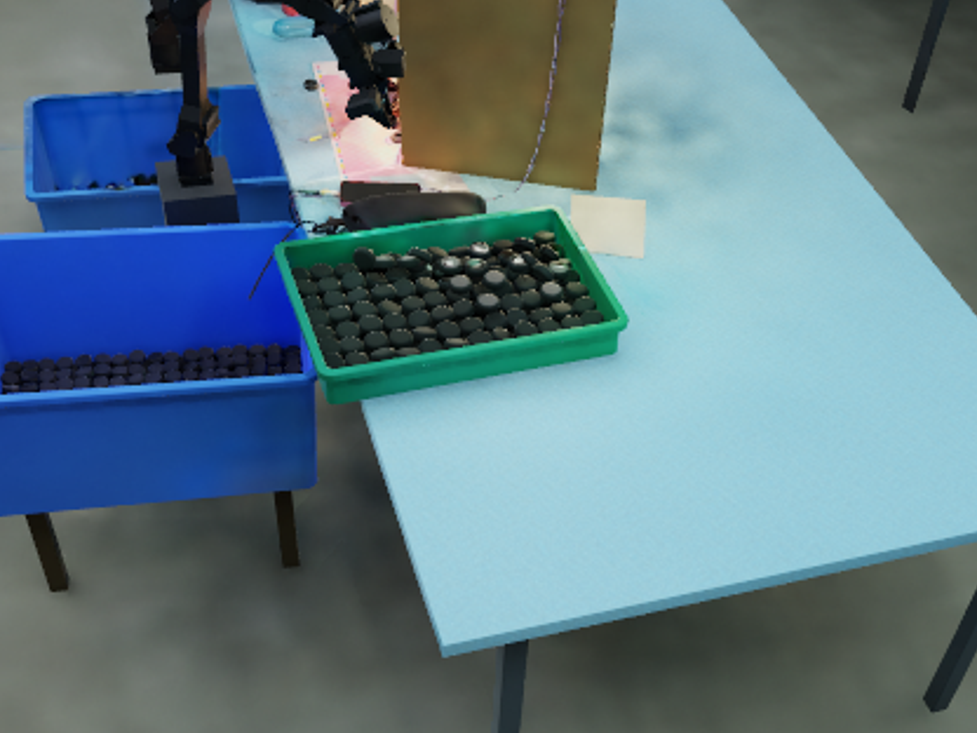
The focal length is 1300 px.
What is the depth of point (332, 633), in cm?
271.5
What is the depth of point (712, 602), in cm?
288.0
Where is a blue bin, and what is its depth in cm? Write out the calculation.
Position in the image: (83, 471)
Endpoints: (112, 230), (127, 504)
Apparent size = sqrt((127 - 112)**2 + (504 - 230)**2) = 274 px
Real size ~ 53.3 cm
Depth = focal length * real size / apparent size = 1300 * 53.3 / 274 = 252.9 cm
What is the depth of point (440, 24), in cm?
250.0
